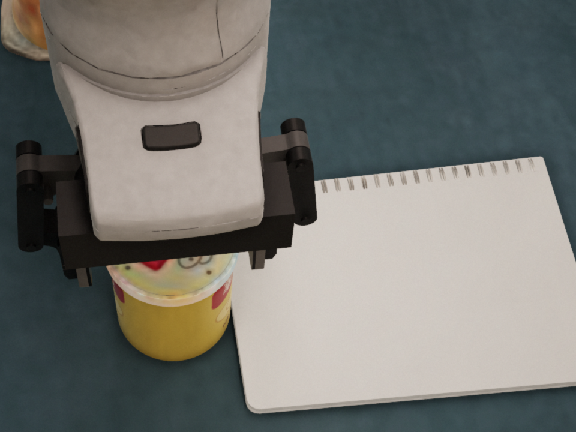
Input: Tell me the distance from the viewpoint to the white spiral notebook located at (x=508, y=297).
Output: ~64.8 centimetres
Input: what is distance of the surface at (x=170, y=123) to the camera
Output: ~40.1 centimetres
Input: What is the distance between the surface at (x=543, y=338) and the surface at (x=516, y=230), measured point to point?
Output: ~7.1 centimetres
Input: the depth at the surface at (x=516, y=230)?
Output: ~67.1 centimetres
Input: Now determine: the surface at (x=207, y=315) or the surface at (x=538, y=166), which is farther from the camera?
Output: the surface at (x=538, y=166)
